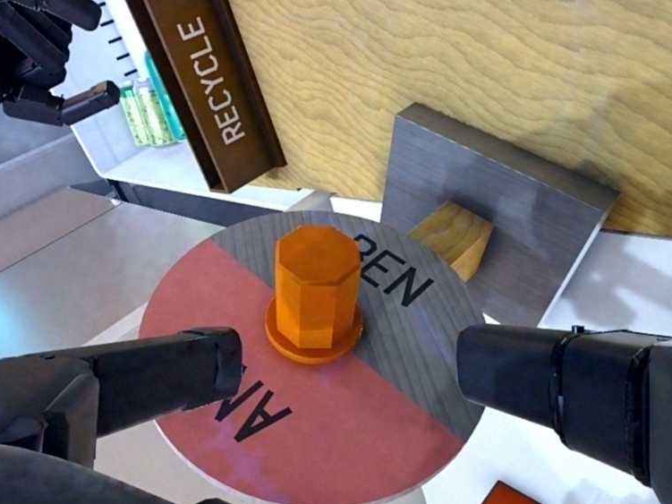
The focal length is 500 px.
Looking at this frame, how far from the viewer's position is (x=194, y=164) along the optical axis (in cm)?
77.9

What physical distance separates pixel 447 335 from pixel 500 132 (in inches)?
4.00

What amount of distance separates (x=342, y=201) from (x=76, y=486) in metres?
0.299

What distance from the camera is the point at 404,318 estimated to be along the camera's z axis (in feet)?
0.562

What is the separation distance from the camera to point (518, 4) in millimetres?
190

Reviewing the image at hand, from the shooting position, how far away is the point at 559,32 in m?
0.186

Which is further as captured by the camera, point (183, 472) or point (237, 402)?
point (183, 472)

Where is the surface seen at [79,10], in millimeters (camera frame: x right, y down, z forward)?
(-153, -144, 288)

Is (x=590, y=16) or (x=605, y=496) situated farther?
(x=605, y=496)

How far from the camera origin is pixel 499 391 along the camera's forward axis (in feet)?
0.358

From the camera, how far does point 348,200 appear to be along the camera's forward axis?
32.0 cm

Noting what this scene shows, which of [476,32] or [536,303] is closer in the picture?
[476,32]

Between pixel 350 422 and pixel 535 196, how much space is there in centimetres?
12.2

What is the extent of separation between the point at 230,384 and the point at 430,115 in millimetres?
167

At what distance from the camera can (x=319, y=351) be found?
0.155m

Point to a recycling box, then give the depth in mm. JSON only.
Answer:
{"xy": [231, 103], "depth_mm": 316}

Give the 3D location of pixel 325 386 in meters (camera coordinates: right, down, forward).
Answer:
(-0.003, 0.041, 0.151)

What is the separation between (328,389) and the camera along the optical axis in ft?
0.492
